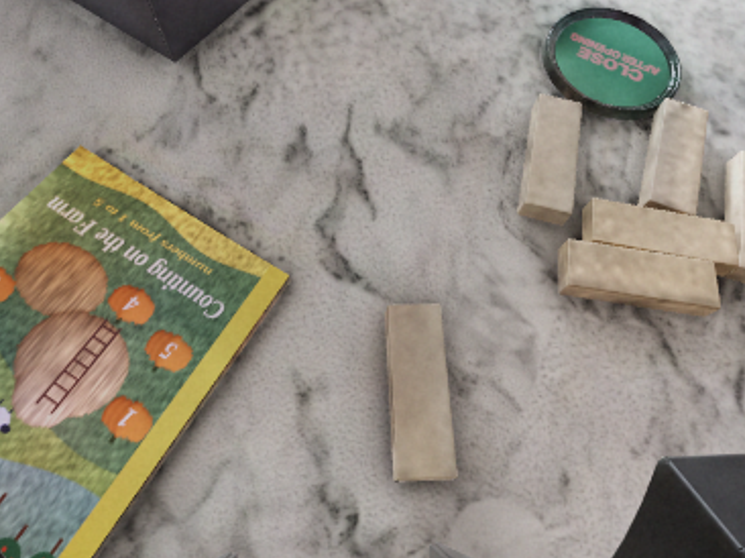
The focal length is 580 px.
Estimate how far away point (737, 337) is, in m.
0.292
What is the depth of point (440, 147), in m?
0.332
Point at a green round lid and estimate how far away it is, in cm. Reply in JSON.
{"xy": [640, 53], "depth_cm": 37.0}
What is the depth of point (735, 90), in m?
0.367
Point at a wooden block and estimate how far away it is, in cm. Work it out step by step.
Location: (418, 335)
Opposite edges: (414, 303), (425, 480)
Apparent span = sqrt((425 - 414)^2 + (480 - 303)^2) = 177 px
True span: about 7.5 cm
Distance = focal length * true span / apparent span = 580 * 7.5 / 177 = 24.6 cm
